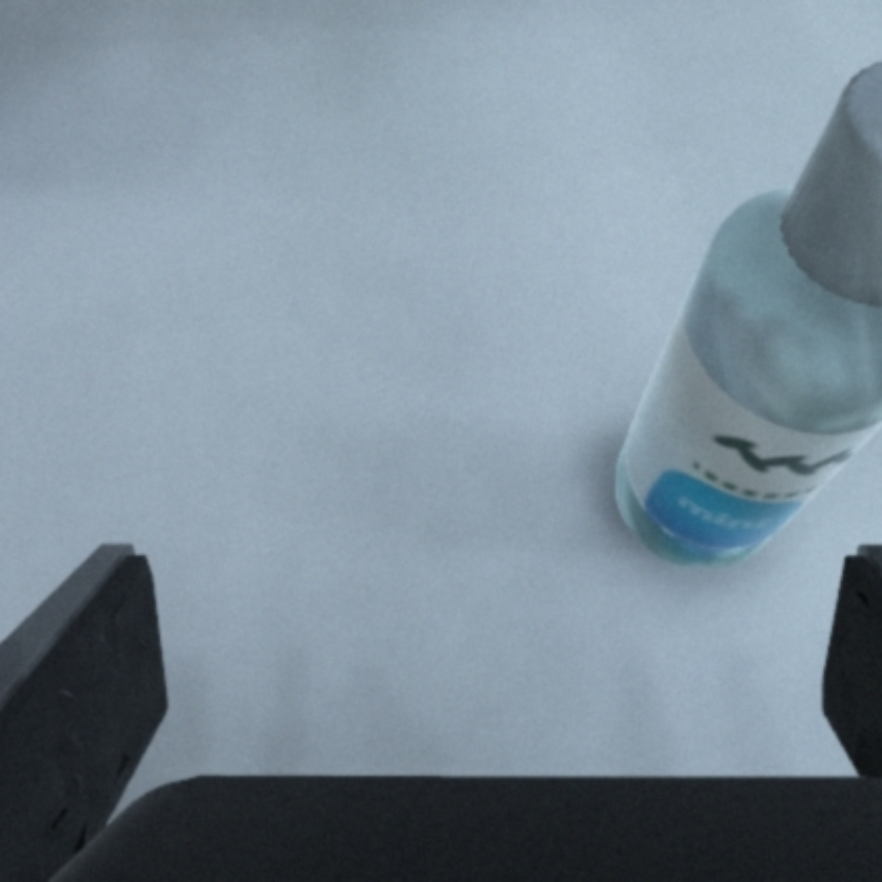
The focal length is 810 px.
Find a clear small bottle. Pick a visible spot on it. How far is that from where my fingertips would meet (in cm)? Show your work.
Where the fingertips would meet: at (495, 632), depth ~ 10.6 cm
Clear small bottle: at (706, 475), depth ~ 15.4 cm
Forward = object depth - fingertip depth = 15.4 - 10.6 = 4.8 cm
Right of the fingertips ~ 4.1 cm
Down from the fingertips ~ -1.5 cm
Straight-line distance = sqrt(forward**2 + right**2 + down**2) = sqrt(4.8**2 + 4.1**2 + (-1.5)**2) = 6.5 cm
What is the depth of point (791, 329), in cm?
11.7
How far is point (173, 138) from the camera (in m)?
0.259
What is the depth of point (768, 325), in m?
0.119
